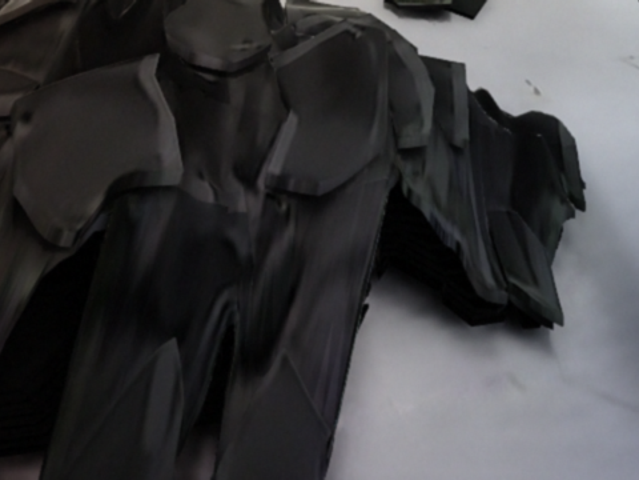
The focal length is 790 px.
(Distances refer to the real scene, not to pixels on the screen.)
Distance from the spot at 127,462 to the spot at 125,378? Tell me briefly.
That's roughly 27 millimetres.

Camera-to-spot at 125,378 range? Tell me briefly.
About 265 millimetres.

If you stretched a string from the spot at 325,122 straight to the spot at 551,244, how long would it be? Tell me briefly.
My estimate is 116 millimetres.

